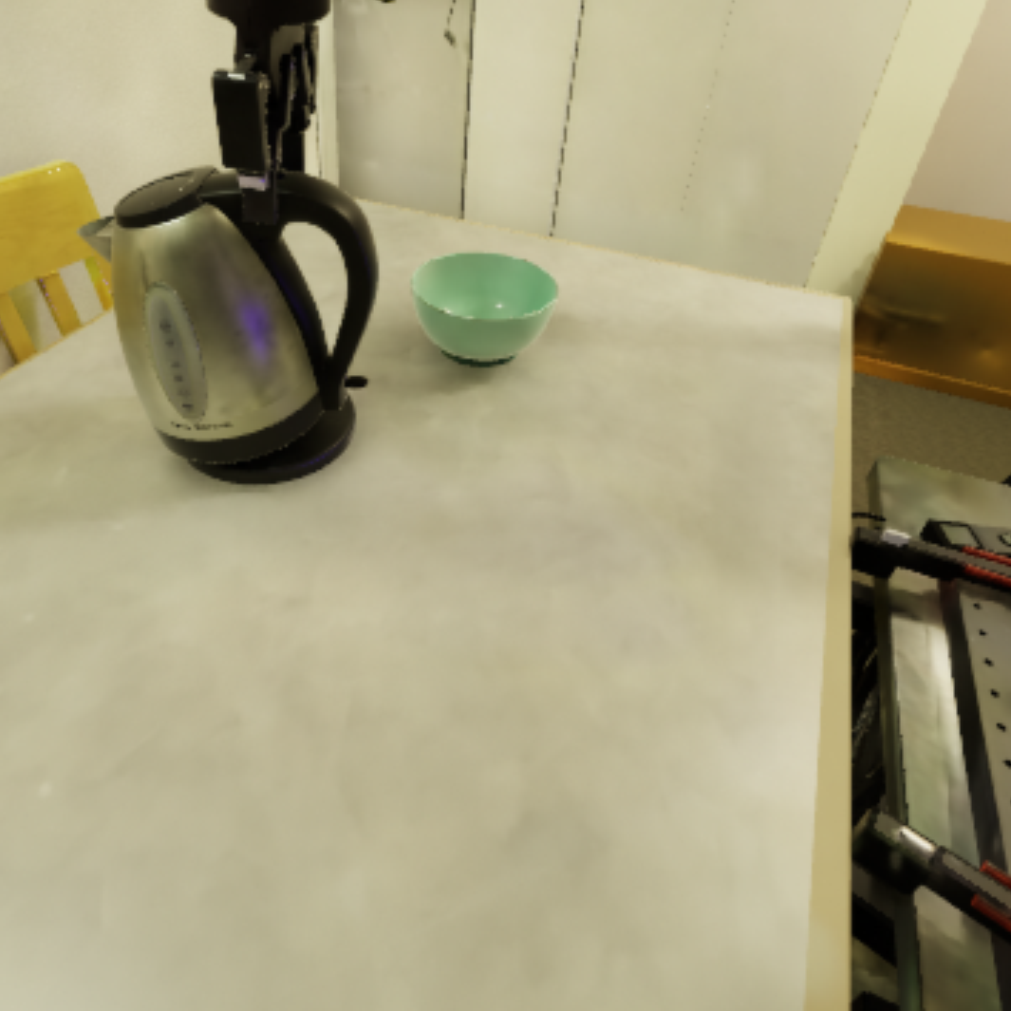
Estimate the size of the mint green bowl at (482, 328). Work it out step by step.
True span ≈ 13.3 cm
Opposite edges: (416, 308), (554, 308)
Span in the image = 554 - 416 = 138 px
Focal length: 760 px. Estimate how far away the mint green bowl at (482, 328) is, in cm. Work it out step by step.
Distance = focal length * true span / span in the image = 760 * 13.3 / 138 = 73.2 cm
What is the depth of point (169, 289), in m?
0.53
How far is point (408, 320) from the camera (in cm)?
85.0
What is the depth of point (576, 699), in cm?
47.4
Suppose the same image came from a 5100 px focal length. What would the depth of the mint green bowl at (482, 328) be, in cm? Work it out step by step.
Distance = focal length * true span / span in the image = 5100 * 13.3 / 138 = 491.5 cm
